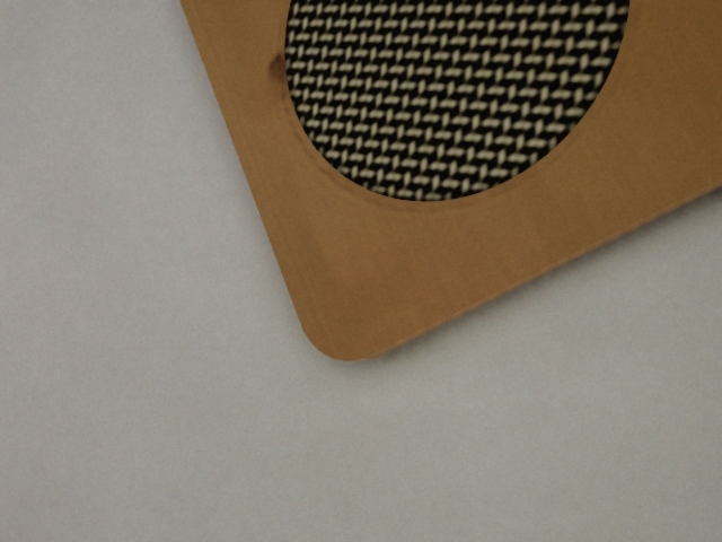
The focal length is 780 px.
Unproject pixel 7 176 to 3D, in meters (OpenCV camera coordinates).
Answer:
(-0.140, -0.037, 0.307)

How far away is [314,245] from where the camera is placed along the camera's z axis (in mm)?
226

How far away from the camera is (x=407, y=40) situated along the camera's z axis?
0.215 m

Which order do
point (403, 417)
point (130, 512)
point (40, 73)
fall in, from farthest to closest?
point (40, 73) > point (130, 512) > point (403, 417)

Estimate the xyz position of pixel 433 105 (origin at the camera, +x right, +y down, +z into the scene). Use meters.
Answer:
(0.020, -0.045, 0.210)

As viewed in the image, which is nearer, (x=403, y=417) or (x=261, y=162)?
(x=403, y=417)

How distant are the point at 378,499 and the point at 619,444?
0.069 metres

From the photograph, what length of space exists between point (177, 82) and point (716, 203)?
0.176m

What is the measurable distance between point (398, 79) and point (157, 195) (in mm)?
100

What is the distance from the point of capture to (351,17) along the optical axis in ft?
0.736

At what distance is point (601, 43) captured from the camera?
7.43 inches

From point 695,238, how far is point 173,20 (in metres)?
0.185

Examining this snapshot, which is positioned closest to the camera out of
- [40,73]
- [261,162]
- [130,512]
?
[261,162]

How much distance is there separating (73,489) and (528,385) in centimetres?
17.3

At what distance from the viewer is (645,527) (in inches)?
7.25

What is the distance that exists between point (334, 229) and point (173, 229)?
69mm

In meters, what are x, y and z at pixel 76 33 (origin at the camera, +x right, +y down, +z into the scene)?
(-0.107, -0.089, 0.293)

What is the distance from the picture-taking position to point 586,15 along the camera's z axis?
19.1cm

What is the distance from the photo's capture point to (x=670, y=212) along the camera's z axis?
18.6 centimetres

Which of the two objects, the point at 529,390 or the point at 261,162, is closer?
the point at 529,390

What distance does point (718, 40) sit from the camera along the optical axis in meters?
0.176

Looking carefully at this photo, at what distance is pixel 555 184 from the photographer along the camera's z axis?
192mm

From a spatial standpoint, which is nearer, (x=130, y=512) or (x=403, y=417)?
(x=403, y=417)
